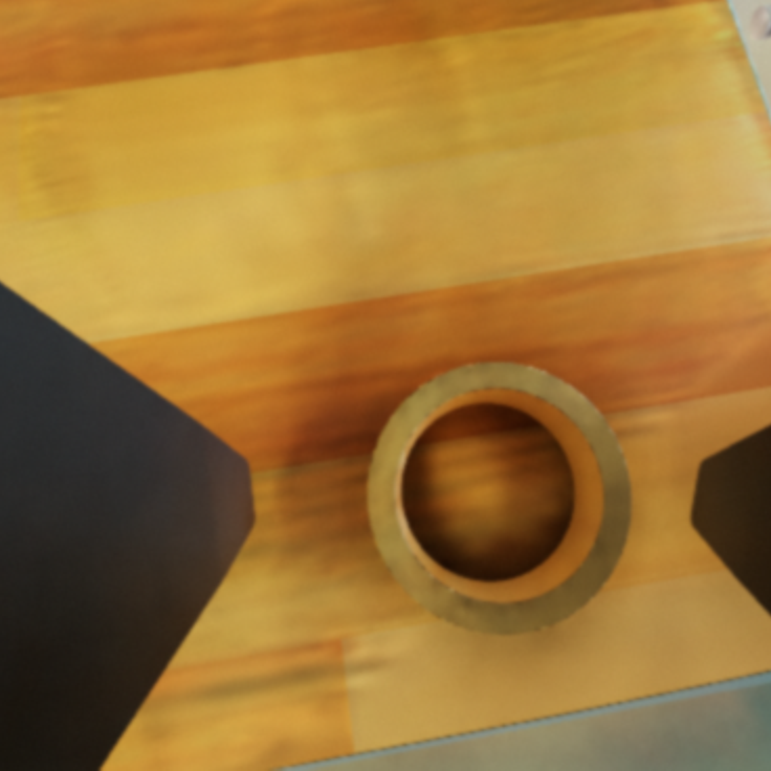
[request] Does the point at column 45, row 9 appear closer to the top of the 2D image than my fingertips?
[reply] Yes.
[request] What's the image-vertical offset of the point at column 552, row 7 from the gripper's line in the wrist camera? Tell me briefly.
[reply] Should be 3.5 in up.
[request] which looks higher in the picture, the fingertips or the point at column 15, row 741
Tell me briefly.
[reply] The fingertips are higher in the picture.
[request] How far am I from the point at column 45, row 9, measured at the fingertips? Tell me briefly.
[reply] About 5.7 in.
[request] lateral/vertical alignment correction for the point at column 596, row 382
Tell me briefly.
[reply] Translate 1.0 in to the right and 0.5 in up.
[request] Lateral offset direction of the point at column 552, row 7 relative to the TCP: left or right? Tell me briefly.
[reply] Looks like right.
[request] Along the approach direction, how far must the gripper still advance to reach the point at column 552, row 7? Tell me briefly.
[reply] 2.5 in more.
